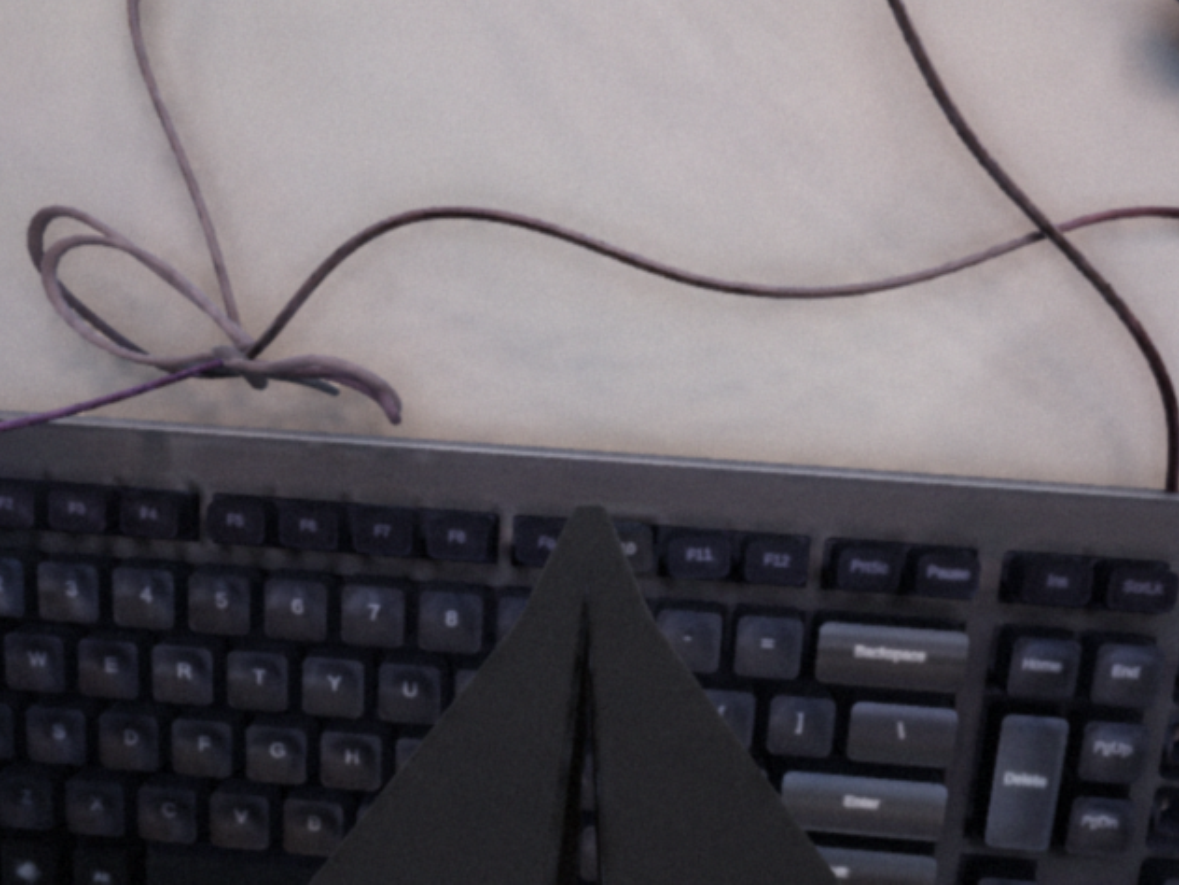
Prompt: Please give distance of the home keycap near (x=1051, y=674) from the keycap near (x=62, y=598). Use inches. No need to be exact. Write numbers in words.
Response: Nine inches

